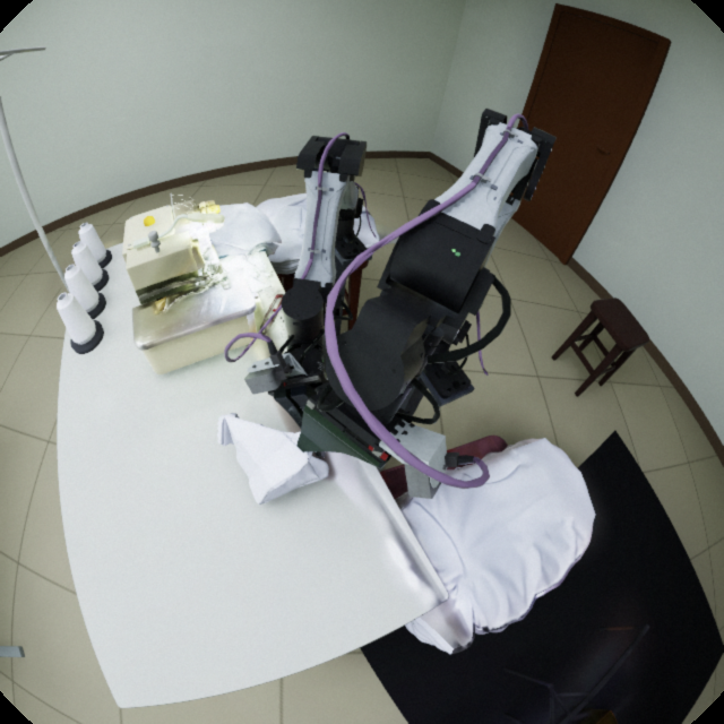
1. what depth is the shiny metal plate located at (210, 308) at
about 521 mm
2. what depth is pixel (45, 525) at
about 839 mm
3. what depth is the dark stool located at (636, 336) at
about 1281 mm
4. what depth is pixel (393, 678) at
about 773 mm
